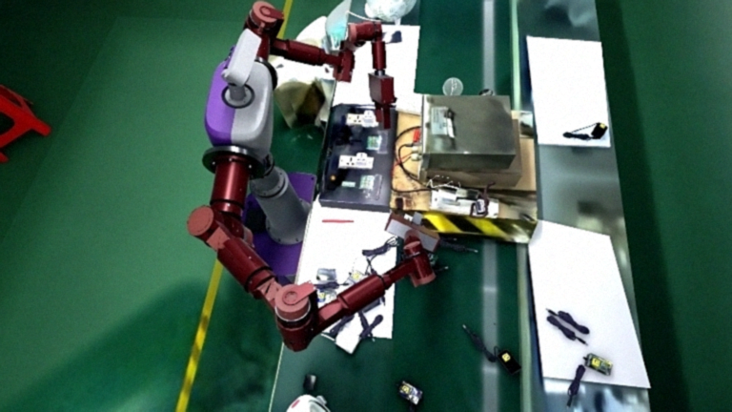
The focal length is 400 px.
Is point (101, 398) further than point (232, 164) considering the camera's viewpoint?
Yes

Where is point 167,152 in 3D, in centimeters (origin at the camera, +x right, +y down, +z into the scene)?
(-127.9, -34.7, 258.3)

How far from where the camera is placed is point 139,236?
2.35 metres

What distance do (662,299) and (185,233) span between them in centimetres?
261.6

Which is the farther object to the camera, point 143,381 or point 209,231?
point 143,381

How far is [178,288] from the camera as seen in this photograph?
2.21 metres

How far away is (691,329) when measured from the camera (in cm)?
199.7

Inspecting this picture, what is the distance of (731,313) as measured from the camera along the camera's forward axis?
201.8cm

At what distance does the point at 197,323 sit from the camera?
212.7cm

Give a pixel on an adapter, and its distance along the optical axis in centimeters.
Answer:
(510, 360), 121.9 centimeters

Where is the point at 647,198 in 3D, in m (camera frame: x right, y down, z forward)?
(1.608, -0.041, 2.291)

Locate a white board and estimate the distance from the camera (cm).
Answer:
(592,278), 133.2 cm

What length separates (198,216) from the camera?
3.316 ft

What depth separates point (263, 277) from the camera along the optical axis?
34.25 inches

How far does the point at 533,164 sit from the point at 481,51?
0.64 metres

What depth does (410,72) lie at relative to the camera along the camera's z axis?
1739 millimetres

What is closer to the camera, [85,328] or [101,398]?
[101,398]

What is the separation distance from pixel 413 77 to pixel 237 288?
1429 mm

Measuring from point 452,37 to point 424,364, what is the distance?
139.3cm
